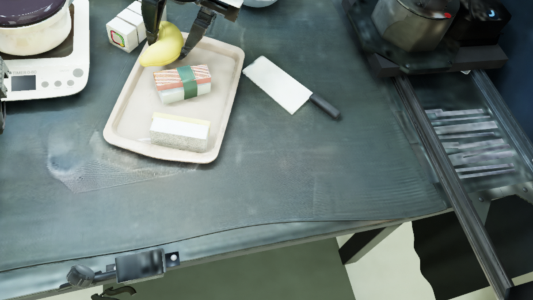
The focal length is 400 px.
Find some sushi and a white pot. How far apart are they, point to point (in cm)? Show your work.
Sushi: at (189, 87), depth ~ 56.4 cm
White pot: at (44, 34), depth ~ 50.8 cm
Difference in the image plane ~ 18.1 cm
Depth difference = 56.4 - 50.8 = 5.6 cm
Distance = sqrt(difference in the image plane**2 + depth difference**2) = sqrt(18.1**2 + 5.6**2) = 18.9 cm
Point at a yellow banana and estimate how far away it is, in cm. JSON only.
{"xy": [168, 34], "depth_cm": 57.5}
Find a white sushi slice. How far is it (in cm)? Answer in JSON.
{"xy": [141, 34], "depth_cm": 61.7}
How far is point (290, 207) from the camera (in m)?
0.524
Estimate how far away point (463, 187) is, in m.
0.580
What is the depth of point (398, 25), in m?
0.658
